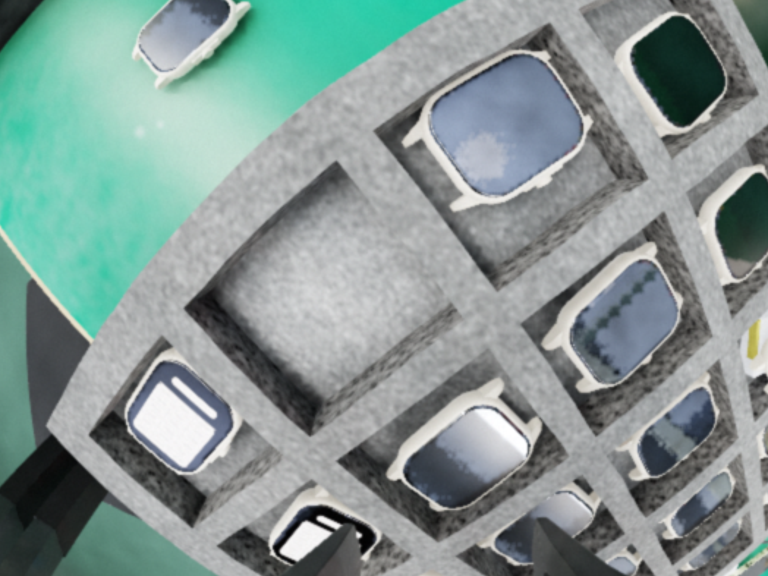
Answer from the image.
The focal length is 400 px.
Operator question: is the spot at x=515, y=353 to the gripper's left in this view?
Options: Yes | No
No
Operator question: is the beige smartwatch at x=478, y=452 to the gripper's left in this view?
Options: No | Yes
No
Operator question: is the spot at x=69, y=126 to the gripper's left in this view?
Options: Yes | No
Yes
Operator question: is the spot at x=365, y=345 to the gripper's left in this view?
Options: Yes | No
Yes
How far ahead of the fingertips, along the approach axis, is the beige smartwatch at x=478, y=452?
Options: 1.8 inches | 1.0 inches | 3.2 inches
1.8 inches
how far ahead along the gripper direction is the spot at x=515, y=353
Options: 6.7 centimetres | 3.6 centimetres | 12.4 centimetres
3.6 centimetres
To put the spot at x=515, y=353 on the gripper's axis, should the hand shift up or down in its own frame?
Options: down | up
up
